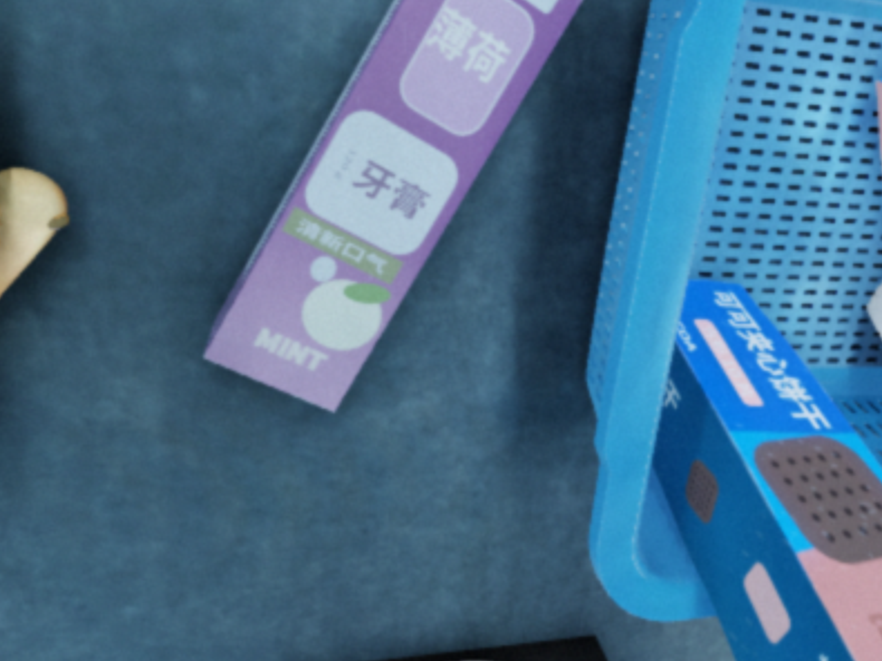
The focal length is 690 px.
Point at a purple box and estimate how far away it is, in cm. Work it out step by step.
Position in the image: (400, 168)
Edges: (323, 126), (457, 206)
Apparent size = √((457 − 323)² + (206 − 126)²) = 156 px
Physical size ≈ 5.7 cm
Depth = focal length × physical size / apparent size = 690 × 5.7 / 156 = 25.2 cm
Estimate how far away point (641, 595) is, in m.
0.238
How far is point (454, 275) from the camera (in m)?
0.305
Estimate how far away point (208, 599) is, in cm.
32.6
